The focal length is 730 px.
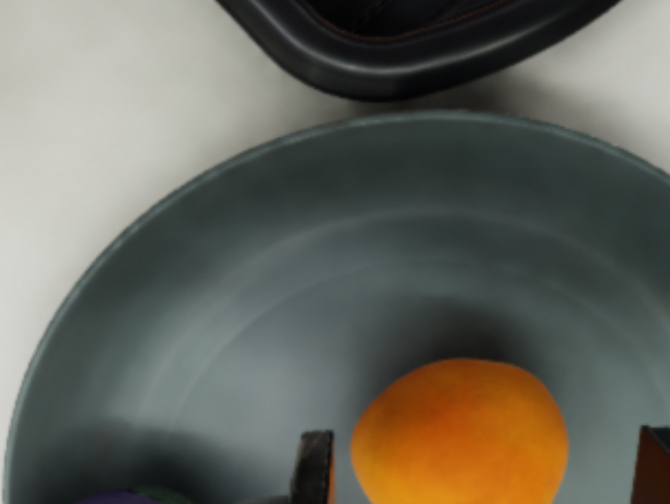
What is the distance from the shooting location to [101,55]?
0.668 feet

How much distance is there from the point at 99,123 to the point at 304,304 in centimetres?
8.1

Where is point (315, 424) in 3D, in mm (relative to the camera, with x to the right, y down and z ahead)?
(-6, 51, 211)

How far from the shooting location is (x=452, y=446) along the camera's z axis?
16.5cm

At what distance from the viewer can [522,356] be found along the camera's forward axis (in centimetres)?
20.6

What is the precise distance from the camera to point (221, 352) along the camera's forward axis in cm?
20.9

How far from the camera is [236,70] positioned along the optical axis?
0.668ft

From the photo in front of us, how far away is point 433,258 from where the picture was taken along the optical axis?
203 mm

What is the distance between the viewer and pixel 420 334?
0.678ft

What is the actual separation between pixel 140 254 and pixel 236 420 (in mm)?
60

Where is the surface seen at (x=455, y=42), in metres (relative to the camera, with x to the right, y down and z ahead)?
(0.028, -0.051, 0.170)

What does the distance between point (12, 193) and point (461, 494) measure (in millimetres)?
157

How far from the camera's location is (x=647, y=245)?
195 millimetres
